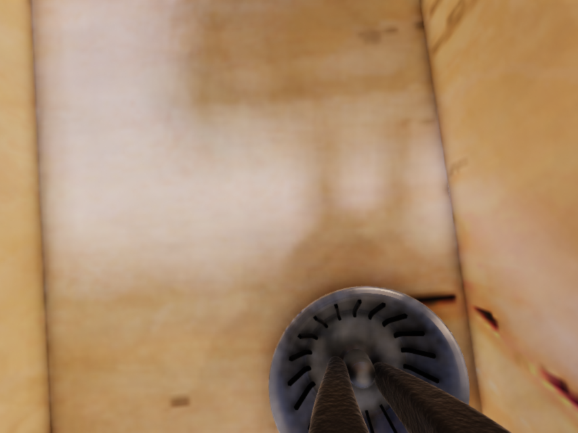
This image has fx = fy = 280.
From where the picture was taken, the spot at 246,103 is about 15.2 cm away.
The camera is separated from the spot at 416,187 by 14.8 cm.
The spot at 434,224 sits 14.6 cm from the camera.
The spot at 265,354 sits 14.3 cm from the camera.
